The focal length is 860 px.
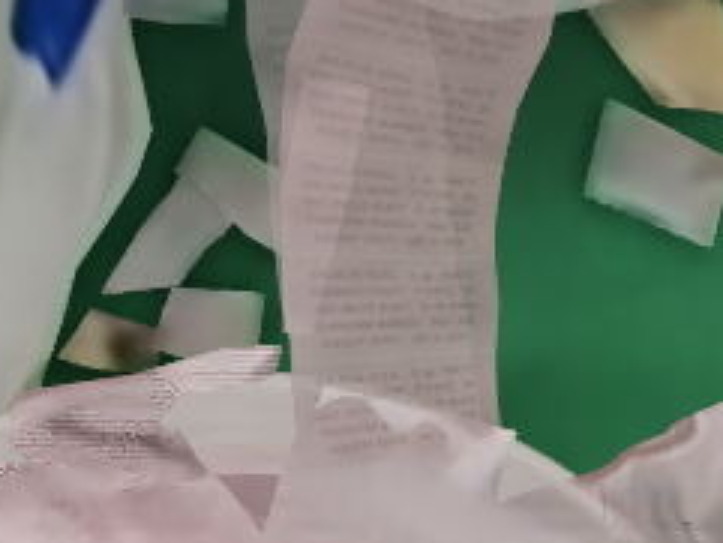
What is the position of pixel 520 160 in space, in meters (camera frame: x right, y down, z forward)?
(0.039, -0.027, 0.224)

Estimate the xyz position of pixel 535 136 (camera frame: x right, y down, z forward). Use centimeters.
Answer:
(4.2, -3.2, 22.5)

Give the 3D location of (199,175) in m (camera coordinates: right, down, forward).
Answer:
(-0.040, -0.023, 0.213)

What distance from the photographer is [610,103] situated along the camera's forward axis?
22.3 cm

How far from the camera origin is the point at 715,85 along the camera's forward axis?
0.741 feet

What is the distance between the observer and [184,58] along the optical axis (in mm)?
219

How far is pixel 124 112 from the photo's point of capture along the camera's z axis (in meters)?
0.209

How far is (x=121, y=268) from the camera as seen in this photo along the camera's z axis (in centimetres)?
20.9

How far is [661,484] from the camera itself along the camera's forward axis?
0.129 meters

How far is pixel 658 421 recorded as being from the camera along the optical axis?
22.0cm

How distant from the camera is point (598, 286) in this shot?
222 mm

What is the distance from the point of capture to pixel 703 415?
0.131 m

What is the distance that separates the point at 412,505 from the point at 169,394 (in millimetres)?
40
